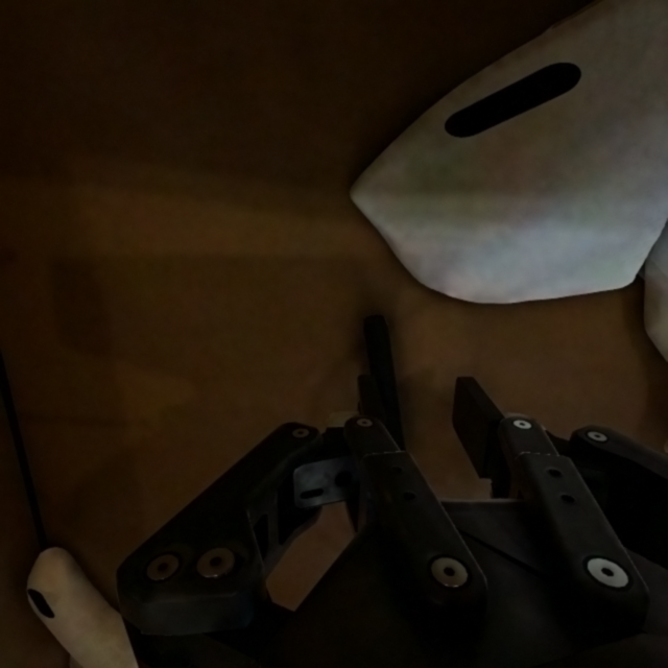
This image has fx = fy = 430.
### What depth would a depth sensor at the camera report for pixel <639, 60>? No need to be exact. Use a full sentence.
The camera's distance to pixel <639, 60> comes out to 0.11 m.

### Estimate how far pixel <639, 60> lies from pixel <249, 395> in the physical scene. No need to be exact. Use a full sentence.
A straight line from pixel <249, 395> to pixel <639, 60> would be 0.18 m long.

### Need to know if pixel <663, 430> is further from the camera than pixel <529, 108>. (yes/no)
Yes.

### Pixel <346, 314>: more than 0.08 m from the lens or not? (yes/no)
Yes.

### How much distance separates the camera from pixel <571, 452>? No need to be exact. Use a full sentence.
The camera is separated from pixel <571, 452> by 0.12 m.

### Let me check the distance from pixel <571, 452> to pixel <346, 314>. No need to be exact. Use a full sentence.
Measured point to point, pixel <571, 452> and pixel <346, 314> are 0.10 m apart.

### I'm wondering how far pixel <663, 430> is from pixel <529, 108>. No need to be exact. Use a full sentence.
Between pixel <529, 108> and pixel <663, 430>, the distance is 0.16 m.

